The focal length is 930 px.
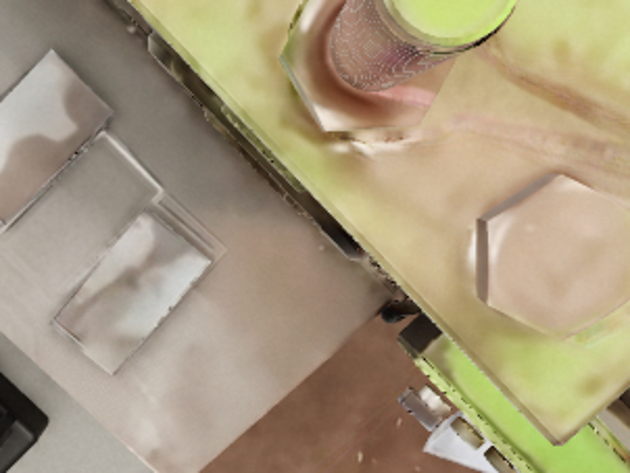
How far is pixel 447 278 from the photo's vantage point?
0.245 meters

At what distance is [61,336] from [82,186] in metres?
0.114

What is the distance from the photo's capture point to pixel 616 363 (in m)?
0.251

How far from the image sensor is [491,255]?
229mm

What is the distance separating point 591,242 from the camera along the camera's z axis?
0.230 meters

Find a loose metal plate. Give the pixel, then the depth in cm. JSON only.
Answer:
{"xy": [57, 111], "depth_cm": 66.7}

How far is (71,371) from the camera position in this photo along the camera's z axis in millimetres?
692

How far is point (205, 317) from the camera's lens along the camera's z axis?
0.697 metres

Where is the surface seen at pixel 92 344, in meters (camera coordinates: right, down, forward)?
(-0.165, 0.081, 0.682)

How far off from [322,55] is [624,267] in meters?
0.089

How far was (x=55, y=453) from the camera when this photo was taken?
3.951 ft

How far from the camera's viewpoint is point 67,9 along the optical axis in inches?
26.29

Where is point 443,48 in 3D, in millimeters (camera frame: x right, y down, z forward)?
(18, -26, 133)

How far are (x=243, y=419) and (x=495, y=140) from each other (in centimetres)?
50.2

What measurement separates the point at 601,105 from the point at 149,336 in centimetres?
50.4
